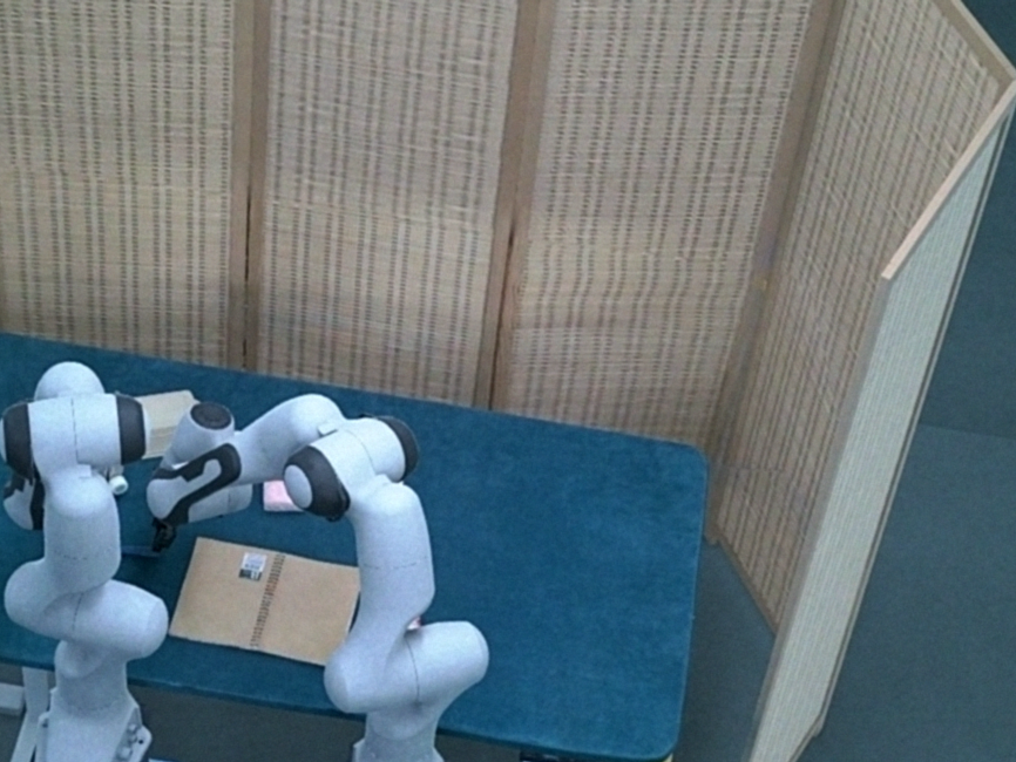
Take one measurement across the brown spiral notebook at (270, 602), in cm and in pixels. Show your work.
Real size ≈ 29.6 cm
Opposite edges: (183, 586), (351, 618)
Size in pixels = √((351 - 183)² + (618 - 586)²) = 171 px
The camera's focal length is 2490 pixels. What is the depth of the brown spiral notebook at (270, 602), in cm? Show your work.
Depth = focal length · real size / size in pixels = 2490 · 29.6 / 171 = 431.0 cm
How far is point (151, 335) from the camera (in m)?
4.947
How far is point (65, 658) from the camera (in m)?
3.885
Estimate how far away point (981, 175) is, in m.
3.854
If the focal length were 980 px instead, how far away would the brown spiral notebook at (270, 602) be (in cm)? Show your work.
Depth = focal length · real size / size in pixels = 980 · 29.6 / 171 = 169.6 cm
